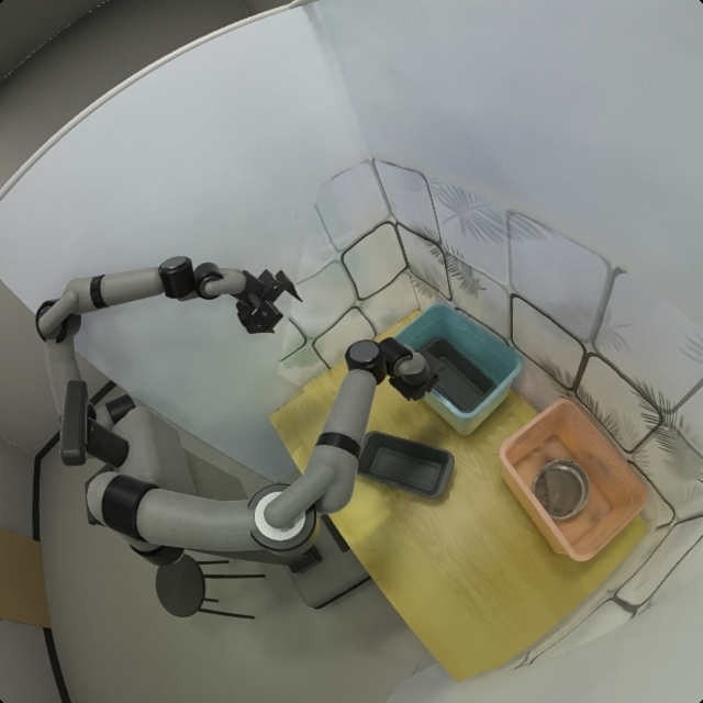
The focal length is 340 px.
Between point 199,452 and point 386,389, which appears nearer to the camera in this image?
point 386,389

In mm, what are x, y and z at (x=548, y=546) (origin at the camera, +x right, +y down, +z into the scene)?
(466, 461, 619)

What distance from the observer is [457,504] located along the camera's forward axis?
0.762 meters

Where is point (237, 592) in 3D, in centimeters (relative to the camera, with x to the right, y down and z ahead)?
(-60.3, 127.9, 142.3)

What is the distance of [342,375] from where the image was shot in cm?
111.2

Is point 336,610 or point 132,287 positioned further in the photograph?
point 336,610

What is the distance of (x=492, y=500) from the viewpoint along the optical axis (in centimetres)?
73.8

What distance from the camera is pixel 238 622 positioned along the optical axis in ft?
4.315

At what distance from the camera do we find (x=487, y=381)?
2.844ft

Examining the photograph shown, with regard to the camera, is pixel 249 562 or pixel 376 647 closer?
pixel 376 647

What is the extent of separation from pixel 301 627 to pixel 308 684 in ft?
1.040

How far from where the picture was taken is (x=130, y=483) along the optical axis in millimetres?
370

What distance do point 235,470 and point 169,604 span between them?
3.089 ft

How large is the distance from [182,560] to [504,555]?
1254mm

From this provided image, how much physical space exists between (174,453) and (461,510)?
66.8 cm

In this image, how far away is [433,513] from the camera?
30.26 inches

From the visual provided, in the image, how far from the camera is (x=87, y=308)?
1.621 ft

